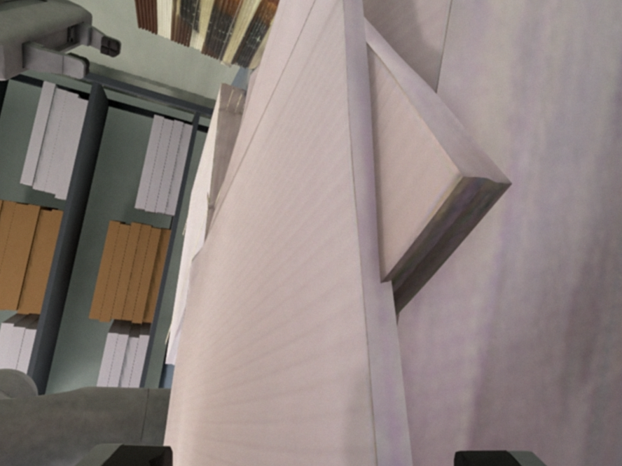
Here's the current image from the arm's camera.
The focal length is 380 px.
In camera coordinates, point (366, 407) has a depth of 80 millimeters.
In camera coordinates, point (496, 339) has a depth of 127 millimeters.
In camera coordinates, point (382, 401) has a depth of 80 millimeters.
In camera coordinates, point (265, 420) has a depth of 131 millimeters.
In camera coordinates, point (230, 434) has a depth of 168 millimeters.
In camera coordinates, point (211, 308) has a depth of 289 millimeters.
